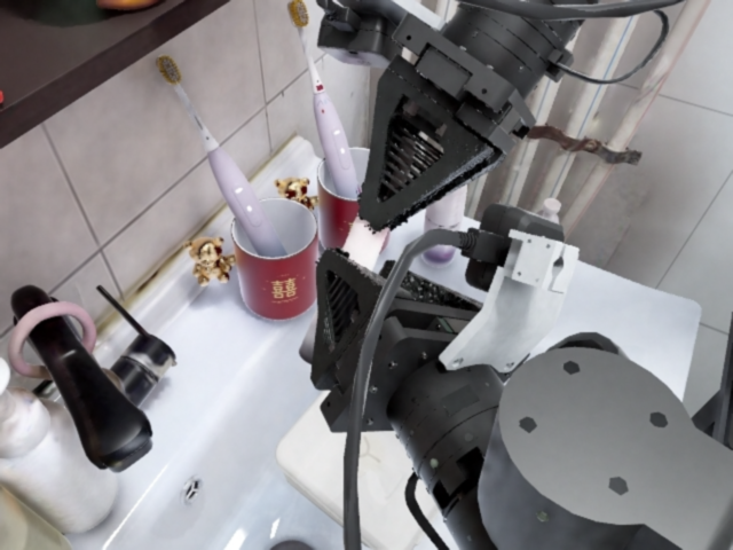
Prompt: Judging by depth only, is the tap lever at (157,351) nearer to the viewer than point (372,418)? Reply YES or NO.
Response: NO

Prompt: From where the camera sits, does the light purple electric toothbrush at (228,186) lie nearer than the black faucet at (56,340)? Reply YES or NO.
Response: NO

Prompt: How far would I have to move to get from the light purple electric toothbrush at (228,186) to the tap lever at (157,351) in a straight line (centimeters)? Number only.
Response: 15.6

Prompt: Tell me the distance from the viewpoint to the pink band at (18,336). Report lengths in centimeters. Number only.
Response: 34.6

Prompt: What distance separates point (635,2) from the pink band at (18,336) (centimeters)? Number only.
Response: 35.7

